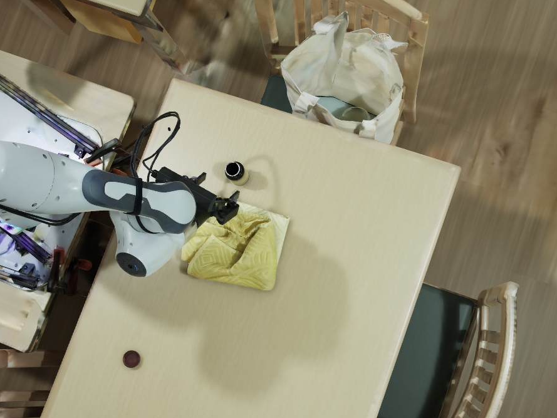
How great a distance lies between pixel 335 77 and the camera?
6.442 ft

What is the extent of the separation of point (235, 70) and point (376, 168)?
108.2 cm

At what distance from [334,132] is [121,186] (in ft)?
2.14

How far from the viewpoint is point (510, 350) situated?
1490 mm

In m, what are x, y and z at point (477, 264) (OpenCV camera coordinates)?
(0.666, 0.185, 2.380)

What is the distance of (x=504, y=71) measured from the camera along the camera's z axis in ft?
8.13

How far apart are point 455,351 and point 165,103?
39.48 inches

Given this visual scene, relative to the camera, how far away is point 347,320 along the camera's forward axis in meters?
1.66

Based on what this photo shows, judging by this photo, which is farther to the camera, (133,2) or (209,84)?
(209,84)

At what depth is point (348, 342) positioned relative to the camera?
1.65m

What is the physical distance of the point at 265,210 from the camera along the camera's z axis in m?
1.71

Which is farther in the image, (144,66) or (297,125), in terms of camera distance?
(144,66)

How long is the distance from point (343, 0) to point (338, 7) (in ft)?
2.76

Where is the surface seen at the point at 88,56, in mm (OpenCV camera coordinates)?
(-722, -581, 2733)

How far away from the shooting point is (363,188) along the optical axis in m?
1.71

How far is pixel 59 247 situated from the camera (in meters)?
1.79
